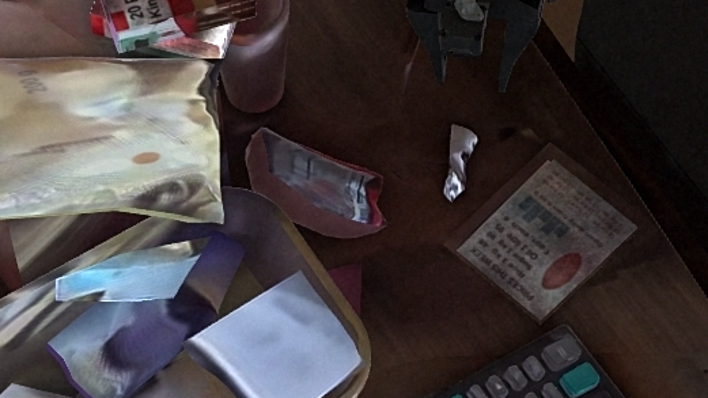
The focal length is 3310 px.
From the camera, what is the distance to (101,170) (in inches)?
78.18

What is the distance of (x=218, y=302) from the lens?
6.622 ft

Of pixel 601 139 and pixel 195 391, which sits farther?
pixel 601 139

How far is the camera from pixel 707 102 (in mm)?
2738

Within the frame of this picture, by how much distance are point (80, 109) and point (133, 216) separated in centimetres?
11.4

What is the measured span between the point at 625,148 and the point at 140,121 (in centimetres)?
36.5

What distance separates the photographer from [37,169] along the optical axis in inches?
78.33

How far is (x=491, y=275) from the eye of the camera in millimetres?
2121

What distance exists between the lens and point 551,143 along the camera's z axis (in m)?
2.167

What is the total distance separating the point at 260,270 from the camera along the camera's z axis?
6.808 feet

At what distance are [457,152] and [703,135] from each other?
60.5cm

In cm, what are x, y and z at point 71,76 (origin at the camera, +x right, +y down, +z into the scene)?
(-17.2, -7.4, 201.7)

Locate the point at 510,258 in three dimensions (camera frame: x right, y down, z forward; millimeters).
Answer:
(100, 38, 2126)

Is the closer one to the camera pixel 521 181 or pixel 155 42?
pixel 155 42

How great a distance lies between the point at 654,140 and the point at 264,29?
71.6 cm

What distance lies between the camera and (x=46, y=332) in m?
2.034
